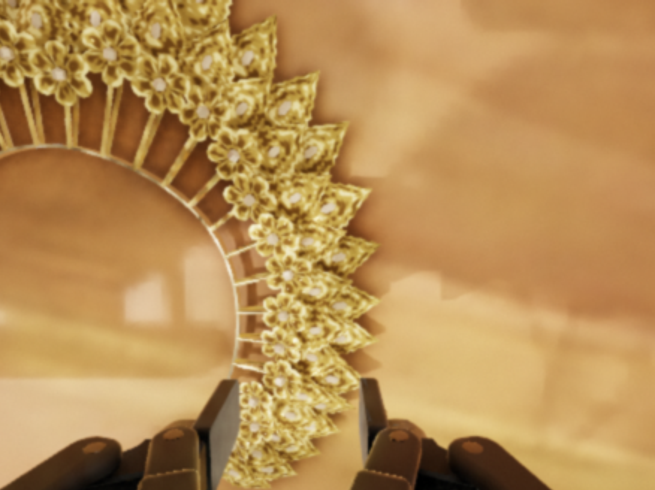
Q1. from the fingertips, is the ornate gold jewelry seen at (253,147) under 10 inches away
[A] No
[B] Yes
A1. B

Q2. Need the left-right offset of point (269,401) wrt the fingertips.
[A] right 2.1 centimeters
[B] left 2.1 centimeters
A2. B

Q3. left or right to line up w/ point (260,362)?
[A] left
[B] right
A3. A

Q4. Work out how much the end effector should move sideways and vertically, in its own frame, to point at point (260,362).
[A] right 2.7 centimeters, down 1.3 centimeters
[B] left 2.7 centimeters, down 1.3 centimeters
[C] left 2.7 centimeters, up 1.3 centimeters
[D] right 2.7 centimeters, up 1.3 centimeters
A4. B

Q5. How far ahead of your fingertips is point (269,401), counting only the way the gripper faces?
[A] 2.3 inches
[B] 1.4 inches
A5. A

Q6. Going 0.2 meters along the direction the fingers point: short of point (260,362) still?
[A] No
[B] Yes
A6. A

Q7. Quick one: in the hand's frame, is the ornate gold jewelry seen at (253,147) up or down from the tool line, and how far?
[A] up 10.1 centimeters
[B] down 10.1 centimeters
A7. A

